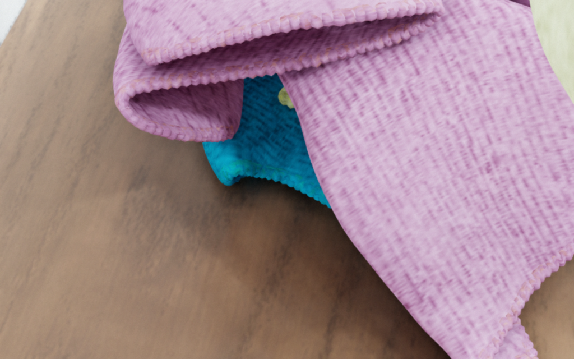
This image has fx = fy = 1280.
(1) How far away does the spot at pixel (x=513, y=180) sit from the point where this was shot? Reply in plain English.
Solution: Depth: 350 millimeters.
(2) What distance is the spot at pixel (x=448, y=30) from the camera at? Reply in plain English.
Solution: I'd say 347 millimeters.
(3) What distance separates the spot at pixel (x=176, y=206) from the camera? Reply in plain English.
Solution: 393 millimeters or so.
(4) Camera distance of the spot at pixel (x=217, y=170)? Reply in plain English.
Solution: It's about 388 millimeters away.
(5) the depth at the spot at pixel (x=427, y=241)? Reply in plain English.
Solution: I'd say 336 millimeters.
